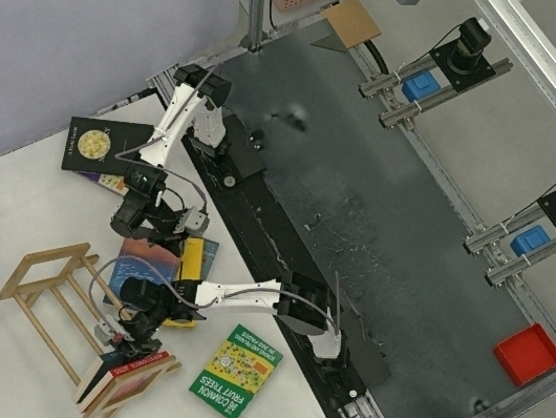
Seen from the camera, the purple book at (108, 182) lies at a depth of 2.2 m.
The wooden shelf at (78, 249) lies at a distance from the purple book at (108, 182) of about 0.3 m.
